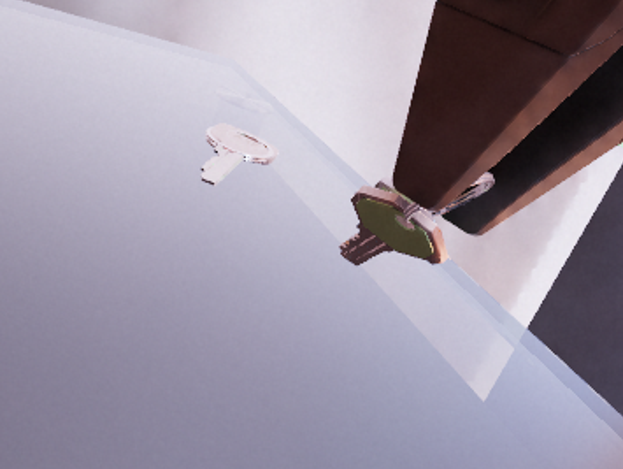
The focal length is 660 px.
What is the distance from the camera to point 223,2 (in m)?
0.39

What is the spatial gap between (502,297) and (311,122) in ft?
1.04

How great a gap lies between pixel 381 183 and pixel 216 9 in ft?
0.92

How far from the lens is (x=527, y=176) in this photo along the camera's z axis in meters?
0.14

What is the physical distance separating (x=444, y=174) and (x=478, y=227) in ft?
0.09

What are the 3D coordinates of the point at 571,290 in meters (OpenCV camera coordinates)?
(0.194, 0.042, 0.479)

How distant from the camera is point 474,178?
122mm

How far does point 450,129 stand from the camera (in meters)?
0.12

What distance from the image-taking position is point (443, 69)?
12.0cm

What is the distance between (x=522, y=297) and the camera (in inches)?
26.81

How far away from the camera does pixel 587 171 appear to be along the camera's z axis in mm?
621

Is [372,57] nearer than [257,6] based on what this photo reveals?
No

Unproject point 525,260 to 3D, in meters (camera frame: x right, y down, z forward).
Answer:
(0.215, 0.027, 0.650)

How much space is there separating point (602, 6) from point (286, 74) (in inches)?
13.49

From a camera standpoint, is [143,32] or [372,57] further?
[372,57]

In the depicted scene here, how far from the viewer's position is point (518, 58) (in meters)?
0.11
